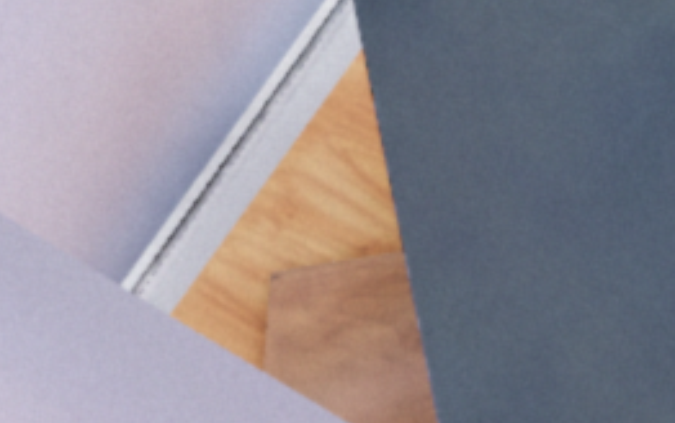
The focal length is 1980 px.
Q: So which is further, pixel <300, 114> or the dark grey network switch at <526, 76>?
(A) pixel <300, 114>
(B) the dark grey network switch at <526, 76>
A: A
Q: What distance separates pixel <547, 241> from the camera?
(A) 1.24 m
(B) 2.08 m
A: A
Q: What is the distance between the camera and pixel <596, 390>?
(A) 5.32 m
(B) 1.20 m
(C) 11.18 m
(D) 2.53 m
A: B
